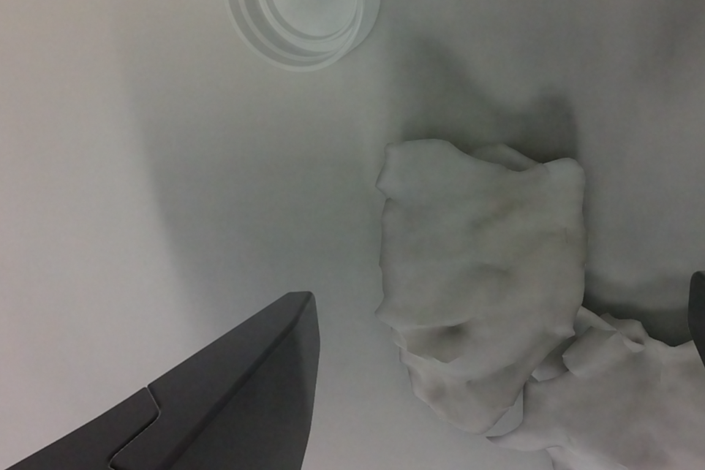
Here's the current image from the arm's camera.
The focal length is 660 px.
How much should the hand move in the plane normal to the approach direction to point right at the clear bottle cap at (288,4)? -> To center the clear bottle cap at (288,4) on the tool axis, the gripper moves 4.1 cm left and 4.5 cm up.
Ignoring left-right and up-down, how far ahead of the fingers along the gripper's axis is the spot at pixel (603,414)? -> Approximately 2.5 cm.
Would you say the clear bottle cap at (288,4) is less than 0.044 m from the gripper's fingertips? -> No
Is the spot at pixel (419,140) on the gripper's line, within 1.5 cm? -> No
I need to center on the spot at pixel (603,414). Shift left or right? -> My answer: right.
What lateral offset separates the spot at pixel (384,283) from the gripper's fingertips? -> Roughly 2.0 cm left for the spot at pixel (384,283).
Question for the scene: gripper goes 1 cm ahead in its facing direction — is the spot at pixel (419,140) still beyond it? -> Yes
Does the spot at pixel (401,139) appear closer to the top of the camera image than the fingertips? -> Yes.
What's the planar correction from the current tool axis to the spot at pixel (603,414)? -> In the gripper's own frame, pointing the fingers straight at the spot at pixel (603,414) calls for a shift of 2.7 cm right and 4.0 cm down.
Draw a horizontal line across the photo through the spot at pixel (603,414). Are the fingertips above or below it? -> The fingertips appear above the spot at pixel (603,414) in the photo.
